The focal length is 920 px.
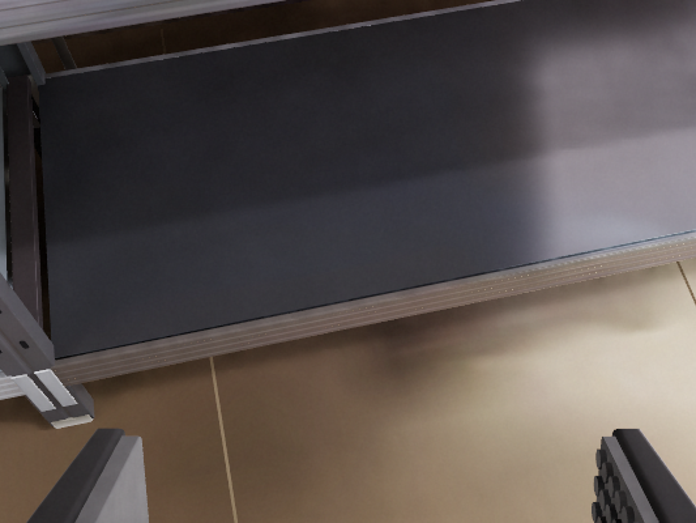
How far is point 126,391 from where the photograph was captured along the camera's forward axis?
3.606 ft

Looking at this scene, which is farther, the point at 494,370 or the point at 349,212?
the point at 494,370

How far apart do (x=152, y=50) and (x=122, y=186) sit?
380mm

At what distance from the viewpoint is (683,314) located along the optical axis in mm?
1128

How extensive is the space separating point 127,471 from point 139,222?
91.5cm

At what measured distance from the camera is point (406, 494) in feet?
3.376

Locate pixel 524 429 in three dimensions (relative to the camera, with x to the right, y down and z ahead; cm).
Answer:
(20.5, 19.5, 106.2)

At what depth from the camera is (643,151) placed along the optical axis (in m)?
1.060

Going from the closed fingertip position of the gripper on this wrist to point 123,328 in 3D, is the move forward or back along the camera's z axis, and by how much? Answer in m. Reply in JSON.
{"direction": "forward", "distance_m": 0.805}

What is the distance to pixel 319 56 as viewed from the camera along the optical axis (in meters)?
1.142

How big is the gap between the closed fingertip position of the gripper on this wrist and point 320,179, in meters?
0.900

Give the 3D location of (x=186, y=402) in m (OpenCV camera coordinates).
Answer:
(-0.191, 0.166, 1.091)

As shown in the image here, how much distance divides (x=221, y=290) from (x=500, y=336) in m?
0.354

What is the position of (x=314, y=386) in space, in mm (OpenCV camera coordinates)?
(-40, 148, 1096)

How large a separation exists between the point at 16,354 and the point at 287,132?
392mm

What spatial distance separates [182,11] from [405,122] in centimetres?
53.6

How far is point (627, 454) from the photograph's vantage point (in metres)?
0.139

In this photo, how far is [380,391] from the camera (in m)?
1.090

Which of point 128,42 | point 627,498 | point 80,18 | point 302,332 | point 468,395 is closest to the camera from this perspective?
point 627,498

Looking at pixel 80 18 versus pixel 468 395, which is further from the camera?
pixel 468 395

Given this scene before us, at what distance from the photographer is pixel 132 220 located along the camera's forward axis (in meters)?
1.032

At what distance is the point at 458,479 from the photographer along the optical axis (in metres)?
1.036

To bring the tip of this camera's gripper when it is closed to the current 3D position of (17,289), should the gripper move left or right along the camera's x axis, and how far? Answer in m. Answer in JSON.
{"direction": "left", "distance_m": 0.352}

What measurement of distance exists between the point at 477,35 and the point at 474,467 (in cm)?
52.9

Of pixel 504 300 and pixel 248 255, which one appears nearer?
pixel 248 255

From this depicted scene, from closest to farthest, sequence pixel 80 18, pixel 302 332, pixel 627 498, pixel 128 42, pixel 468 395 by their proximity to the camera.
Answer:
pixel 627 498
pixel 80 18
pixel 302 332
pixel 468 395
pixel 128 42

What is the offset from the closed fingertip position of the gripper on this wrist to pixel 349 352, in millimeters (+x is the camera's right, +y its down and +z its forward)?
(-2, 77, 954)
